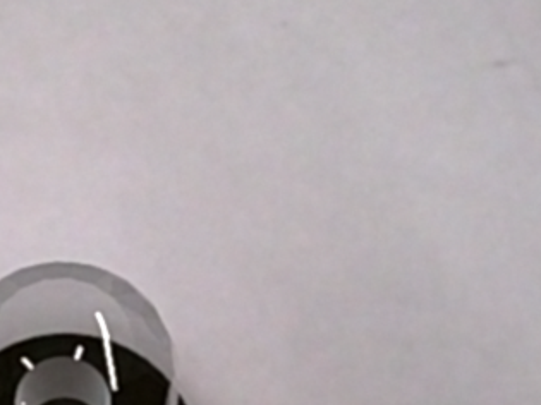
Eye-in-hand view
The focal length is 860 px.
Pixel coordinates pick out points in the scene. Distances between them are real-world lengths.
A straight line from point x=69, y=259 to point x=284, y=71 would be 83mm long.
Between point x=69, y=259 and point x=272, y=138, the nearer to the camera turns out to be point x=69, y=259.
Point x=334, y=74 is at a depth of 249mm.
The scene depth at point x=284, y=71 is 247mm.
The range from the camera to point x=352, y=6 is 264mm.
